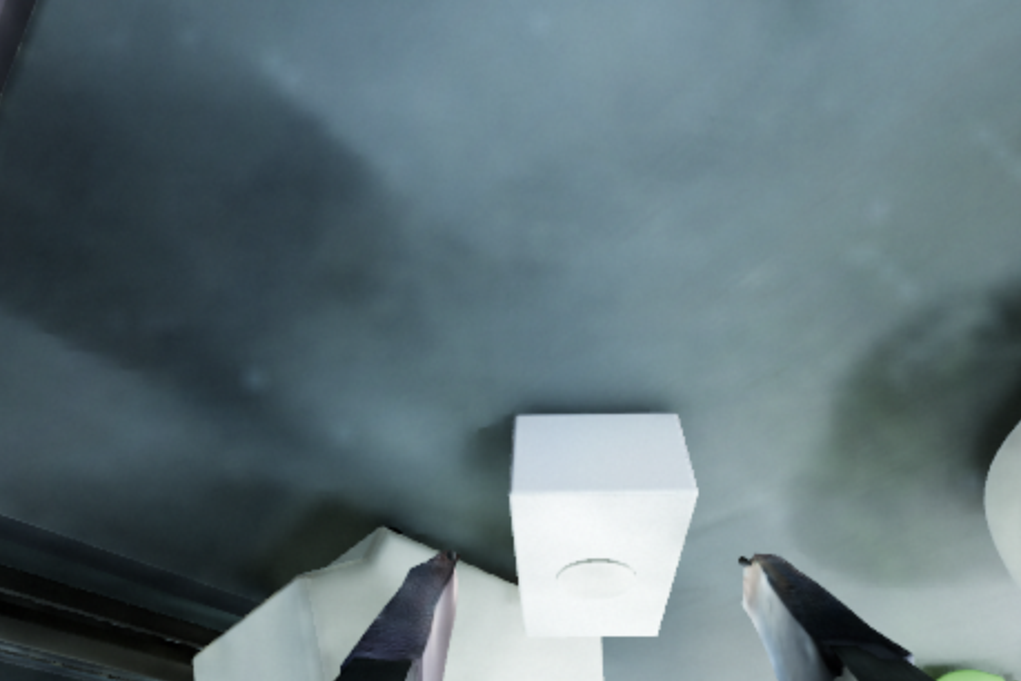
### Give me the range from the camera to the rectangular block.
Approximately 12.1 cm

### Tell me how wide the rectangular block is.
Approximately 3.8 cm

